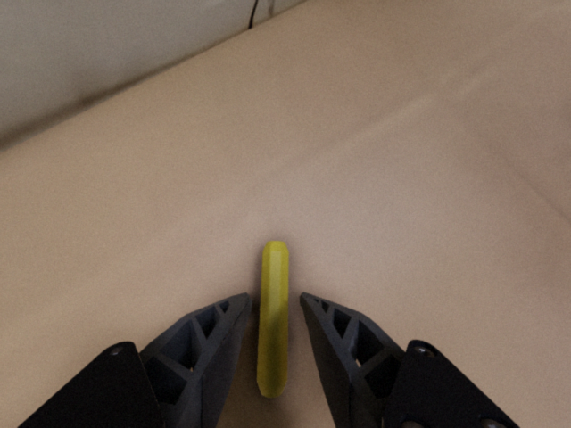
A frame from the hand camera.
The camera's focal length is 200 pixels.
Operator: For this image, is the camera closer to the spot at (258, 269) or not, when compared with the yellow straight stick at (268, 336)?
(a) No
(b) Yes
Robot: a
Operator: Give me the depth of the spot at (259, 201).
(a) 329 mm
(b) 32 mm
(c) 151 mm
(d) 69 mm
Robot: c
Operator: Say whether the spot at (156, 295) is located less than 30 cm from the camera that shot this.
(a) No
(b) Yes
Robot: b
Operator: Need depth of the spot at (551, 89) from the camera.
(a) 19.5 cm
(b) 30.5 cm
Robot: a
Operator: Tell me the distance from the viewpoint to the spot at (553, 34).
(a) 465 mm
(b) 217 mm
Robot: b
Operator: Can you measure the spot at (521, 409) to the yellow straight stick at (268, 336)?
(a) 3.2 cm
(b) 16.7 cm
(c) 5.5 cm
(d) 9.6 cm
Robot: b
